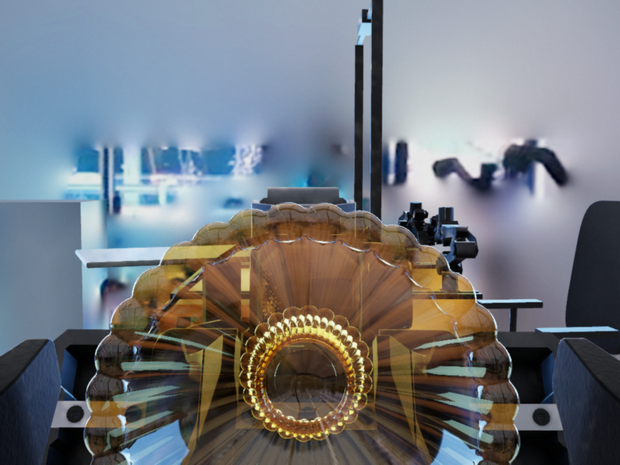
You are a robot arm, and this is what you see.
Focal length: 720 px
The estimated depth of the spot at (529, 344) from the camera is 26 cm.
The camera depth at the spot at (585, 413) is 10 cm.
From the lens, the spot at (75, 458) is about 26 cm away.
The picture puts the spot at (554, 444) at a depth of 25 cm.
Of the pair the spot at (49, 404) and the spot at (524, 420), the one farther out is the spot at (524, 420).
The Euclidean distance from the spot at (554, 444) to the spot at (585, 413) measures 16 cm.
From where the picture was taken, the spot at (62, 402) is about 25 cm away.
